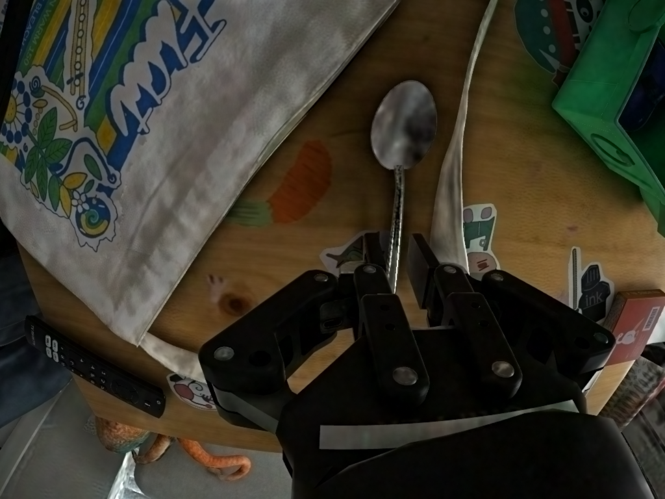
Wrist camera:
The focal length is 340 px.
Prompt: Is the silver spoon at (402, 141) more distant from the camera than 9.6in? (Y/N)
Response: N

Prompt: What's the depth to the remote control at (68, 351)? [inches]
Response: 8.8

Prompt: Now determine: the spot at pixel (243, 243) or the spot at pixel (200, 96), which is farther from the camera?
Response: spot at pixel (243, 243)

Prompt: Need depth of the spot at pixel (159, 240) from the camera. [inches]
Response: 7.2

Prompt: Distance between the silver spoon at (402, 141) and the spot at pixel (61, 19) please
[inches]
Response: 8.6

